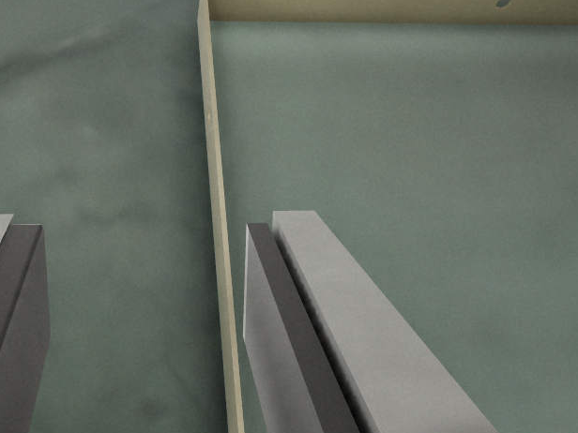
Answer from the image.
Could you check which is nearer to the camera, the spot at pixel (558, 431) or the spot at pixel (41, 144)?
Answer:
The spot at pixel (558, 431)
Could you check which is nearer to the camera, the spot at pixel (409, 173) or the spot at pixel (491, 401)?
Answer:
The spot at pixel (491, 401)
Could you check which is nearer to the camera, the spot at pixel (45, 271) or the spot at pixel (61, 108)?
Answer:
The spot at pixel (45, 271)
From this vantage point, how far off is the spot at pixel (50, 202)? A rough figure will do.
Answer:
18 cm
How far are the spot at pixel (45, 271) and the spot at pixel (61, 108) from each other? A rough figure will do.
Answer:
12 cm
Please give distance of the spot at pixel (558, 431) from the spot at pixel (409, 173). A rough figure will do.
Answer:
6 cm
